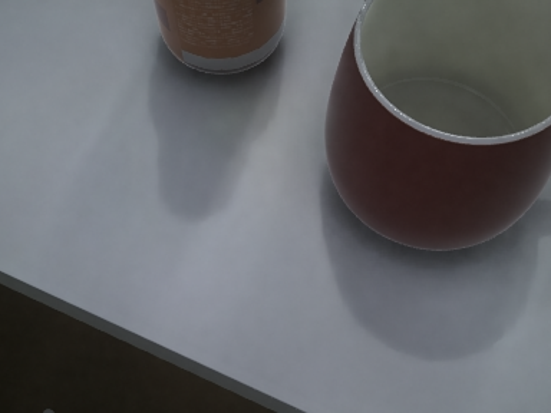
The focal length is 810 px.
Input: If I'm looking through this camera, how far away is pixel [335, 50]?
a: 17 cm
b: 58 cm
c: 25 cm
d: 38 cm
Output: d
Input: How much distance separates the camera from the red brown cup at [462, 132]?
a: 53 cm
b: 80 cm
c: 35 cm
d: 23 cm
Output: c
Input: What depth would a depth sensor at the camera report for pixel [376, 93]?
a: 15 cm
b: 27 cm
Output: b
Input: What's the depth to pixel [512, 119]?
a: 35 cm
b: 184 cm
c: 61 cm
d: 106 cm
Output: a
Input: How far would I have to move to get from the red brown cup at [462, 132] to pixel [419, 15] in a straight line?
a: 6 cm
b: 11 cm
Output: a
Input: Work out how far pixel [231, 45] is from the camera's viewpoint.
a: 16 cm
b: 35 cm
c: 24 cm
d: 51 cm
Output: b
Input: What's the distance from my viewpoint to pixel [457, 254]?
a: 62 cm
b: 34 cm
Output: b
Input: distance from camera to pixel [419, 15]?
a: 32 cm
b: 48 cm
c: 72 cm
Output: a
